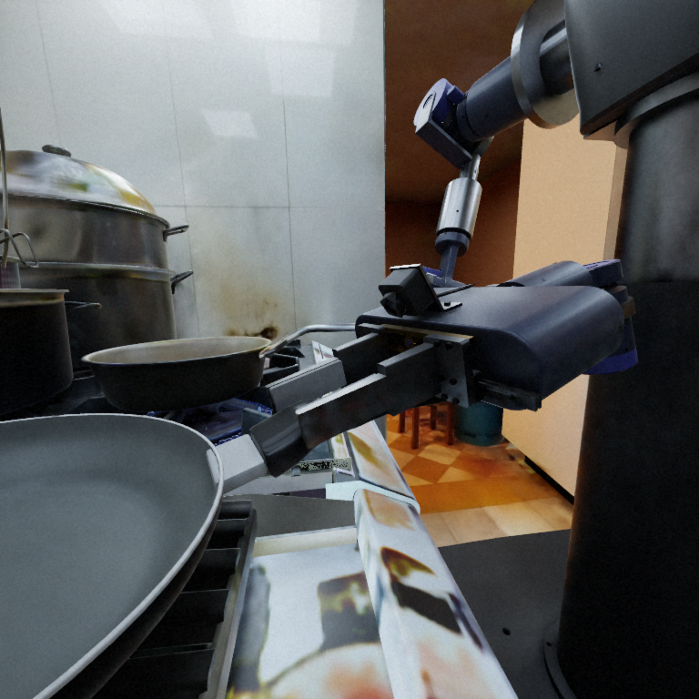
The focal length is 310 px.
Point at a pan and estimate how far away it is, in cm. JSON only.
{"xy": [210, 372], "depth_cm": 31.2}
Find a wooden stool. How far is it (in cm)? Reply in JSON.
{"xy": [415, 445], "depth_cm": 196.7}
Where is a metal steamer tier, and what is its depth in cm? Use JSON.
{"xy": [92, 227], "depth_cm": 50.2}
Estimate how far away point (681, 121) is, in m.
0.298
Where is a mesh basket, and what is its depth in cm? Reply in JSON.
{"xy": [11, 262], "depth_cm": 33.3}
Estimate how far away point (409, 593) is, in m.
0.166
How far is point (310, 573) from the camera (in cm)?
20.3
